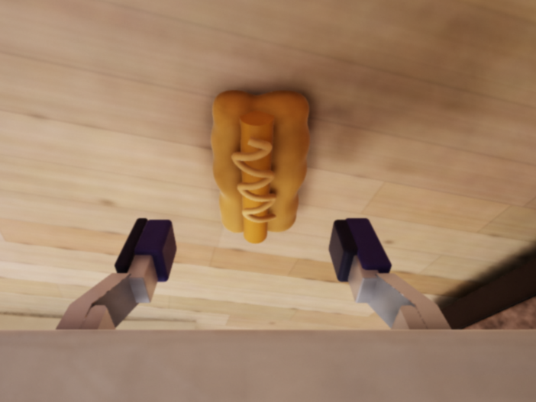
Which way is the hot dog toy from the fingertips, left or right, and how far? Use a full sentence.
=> The left/right gap between the gripper fingers and the hot dog toy measures 0.5 centimetres to the left.
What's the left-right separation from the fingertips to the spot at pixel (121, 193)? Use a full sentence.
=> Seen from the wrist camera, the spot at pixel (121, 193) is offset from the fingertips by 8.7 centimetres to the left.
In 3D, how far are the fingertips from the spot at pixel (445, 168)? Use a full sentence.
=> The distance separating the spot at pixel (445, 168) from the fingertips is 12.7 centimetres.
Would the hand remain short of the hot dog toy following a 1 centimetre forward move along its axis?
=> Yes.
